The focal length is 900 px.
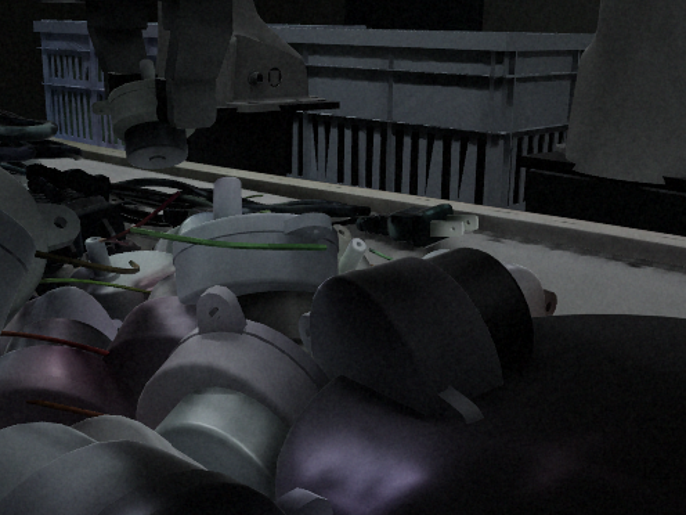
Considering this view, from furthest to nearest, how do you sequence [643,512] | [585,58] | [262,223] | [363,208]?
[585,58] → [363,208] → [262,223] → [643,512]

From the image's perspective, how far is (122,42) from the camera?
0.38m

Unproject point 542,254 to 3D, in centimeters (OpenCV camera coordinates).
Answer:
(9.2, -0.2, 41.1)

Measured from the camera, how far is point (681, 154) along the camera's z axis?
1.941 ft

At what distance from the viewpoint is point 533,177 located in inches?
26.11

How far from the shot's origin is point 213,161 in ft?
3.45

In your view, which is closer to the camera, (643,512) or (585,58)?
(643,512)

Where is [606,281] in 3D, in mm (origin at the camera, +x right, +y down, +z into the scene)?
(108, 10, 367)

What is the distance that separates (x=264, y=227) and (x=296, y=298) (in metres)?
0.01

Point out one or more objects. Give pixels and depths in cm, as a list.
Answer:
- crate [69, 40]: 191.1 cm
- black power cord [437, 223]: 40.6 cm

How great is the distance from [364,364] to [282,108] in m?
0.97

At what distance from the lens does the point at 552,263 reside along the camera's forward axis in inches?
15.51

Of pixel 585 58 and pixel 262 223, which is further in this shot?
pixel 585 58

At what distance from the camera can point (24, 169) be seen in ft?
1.51

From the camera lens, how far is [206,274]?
6.67 inches

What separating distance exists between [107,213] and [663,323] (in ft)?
0.68

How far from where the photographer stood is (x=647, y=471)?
100 mm

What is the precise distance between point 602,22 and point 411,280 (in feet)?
1.82
